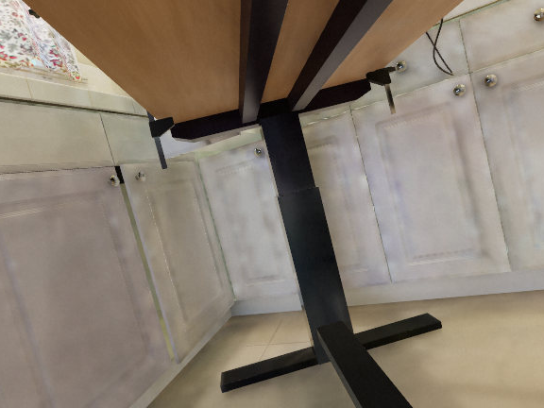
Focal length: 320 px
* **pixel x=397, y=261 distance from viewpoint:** 109.4 cm
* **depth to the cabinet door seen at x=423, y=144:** 101.3 cm
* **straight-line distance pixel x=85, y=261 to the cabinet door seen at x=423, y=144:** 100.0 cm
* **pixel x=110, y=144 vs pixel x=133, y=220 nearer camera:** pixel x=110, y=144
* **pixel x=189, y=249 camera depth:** 111.2 cm
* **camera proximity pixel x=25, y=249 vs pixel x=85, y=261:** pixel x=25, y=249
